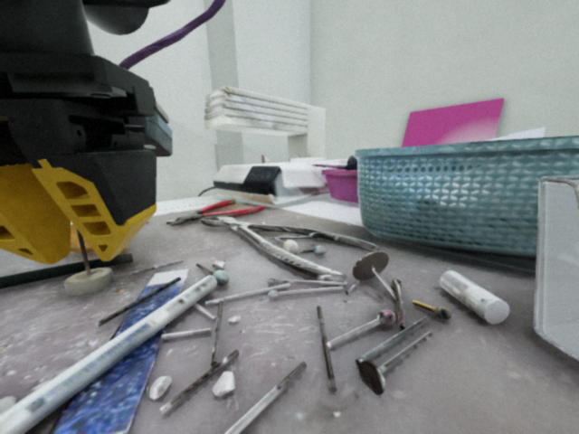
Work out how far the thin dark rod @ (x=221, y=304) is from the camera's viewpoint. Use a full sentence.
The estimated depth of the thin dark rod @ (x=221, y=304) from the camera is 11.9 cm.
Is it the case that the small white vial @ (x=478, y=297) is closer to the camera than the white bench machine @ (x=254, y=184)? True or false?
True.
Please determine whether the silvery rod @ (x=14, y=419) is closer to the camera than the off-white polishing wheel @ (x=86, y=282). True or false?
True.
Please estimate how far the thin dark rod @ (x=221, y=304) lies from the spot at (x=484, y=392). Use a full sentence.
Measured point to point, the thin dark rod @ (x=221, y=304) and the spot at (x=484, y=392) are 10.8 cm apart.
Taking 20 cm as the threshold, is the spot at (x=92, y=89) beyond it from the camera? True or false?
False.
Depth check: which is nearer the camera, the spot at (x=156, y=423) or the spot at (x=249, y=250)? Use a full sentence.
From the camera's viewpoint, the closer of the spot at (x=156, y=423) and the spot at (x=249, y=250) is the spot at (x=156, y=423).
